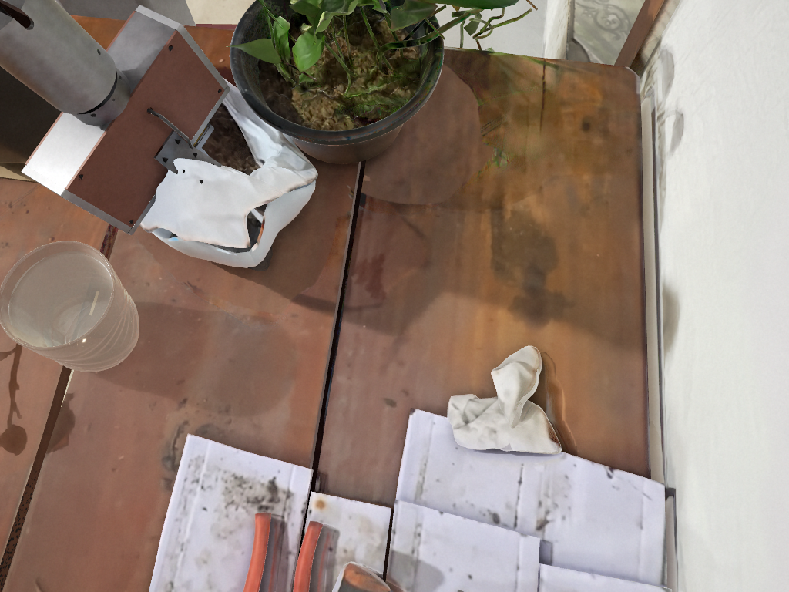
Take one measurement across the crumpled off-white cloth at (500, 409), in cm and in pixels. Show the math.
Actual size ≈ 7.6 cm
Opposite edges: (449, 421), (532, 402)
Size in the image = √((532 - 449)² + (421 - 402)²) = 85 px
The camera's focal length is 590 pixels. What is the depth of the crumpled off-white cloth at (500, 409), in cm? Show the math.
Distance from the camera = focal length × actual size / size in the image = 590 × 7.6 / 85 = 52.8 cm
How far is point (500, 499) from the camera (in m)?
0.505
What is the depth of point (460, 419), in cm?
51.9
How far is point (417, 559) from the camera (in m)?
0.480
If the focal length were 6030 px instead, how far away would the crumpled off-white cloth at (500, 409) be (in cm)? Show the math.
Distance from the camera = focal length × actual size / size in the image = 6030 × 7.6 / 85 = 539.2 cm
